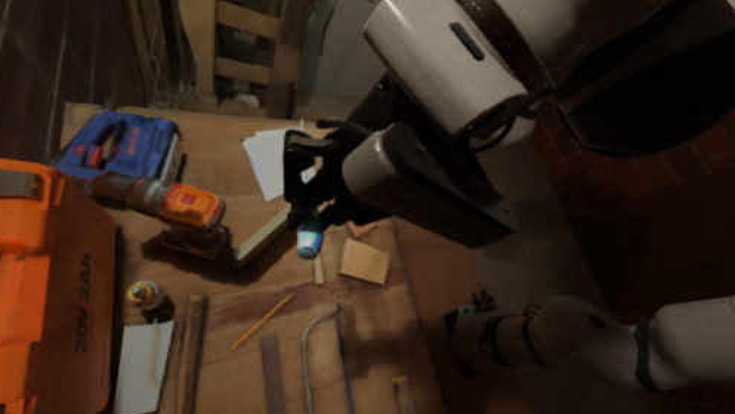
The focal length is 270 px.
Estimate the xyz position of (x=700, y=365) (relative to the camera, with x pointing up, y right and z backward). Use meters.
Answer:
(-0.223, 0.466, -0.375)

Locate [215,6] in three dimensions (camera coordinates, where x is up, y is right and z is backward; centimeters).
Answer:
(76.8, -58.6, -105.1)

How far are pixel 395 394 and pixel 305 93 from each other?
1763 millimetres

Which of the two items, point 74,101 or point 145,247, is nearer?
point 145,247

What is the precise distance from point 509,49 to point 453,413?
84.6cm

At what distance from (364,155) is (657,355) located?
0.635m

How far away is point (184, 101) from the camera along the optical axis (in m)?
1.276

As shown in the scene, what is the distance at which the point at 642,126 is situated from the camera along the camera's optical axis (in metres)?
0.178

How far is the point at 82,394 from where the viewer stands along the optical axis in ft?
1.162

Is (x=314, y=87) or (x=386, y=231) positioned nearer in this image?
(x=386, y=231)

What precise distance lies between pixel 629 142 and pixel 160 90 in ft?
5.654

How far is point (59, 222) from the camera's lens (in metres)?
0.337

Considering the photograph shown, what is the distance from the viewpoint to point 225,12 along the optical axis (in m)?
1.075

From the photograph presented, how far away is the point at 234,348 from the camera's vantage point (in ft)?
1.772

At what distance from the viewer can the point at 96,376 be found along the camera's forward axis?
39.6 centimetres

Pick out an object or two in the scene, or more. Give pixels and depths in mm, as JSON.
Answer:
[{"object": "orange cordless drill", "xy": [190, 212], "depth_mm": 389}, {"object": "tan flat block", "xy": [354, 255], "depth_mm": 697}, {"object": "white rectangular block", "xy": [136, 386], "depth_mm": 452}]

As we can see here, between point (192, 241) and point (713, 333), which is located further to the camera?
point (192, 241)

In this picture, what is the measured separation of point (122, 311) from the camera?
490 millimetres
